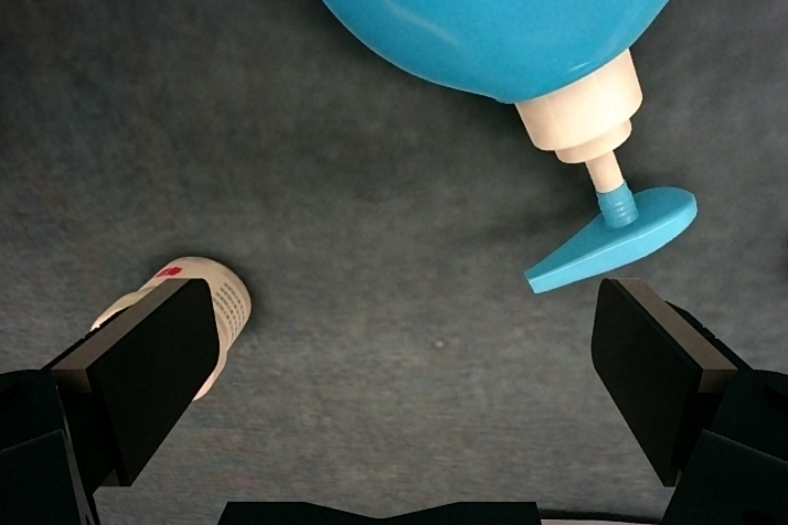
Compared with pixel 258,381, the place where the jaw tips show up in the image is higher.
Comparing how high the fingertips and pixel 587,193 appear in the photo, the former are lower.
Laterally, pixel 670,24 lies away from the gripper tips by 8.8 cm to the right.
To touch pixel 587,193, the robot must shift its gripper 7.2 cm to the right, 0.6 cm up and 9.3 cm forward.
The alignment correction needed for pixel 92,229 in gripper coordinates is 15.5 cm to the left and 1.8 cm down.
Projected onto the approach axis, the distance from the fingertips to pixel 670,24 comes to 8.1 cm.
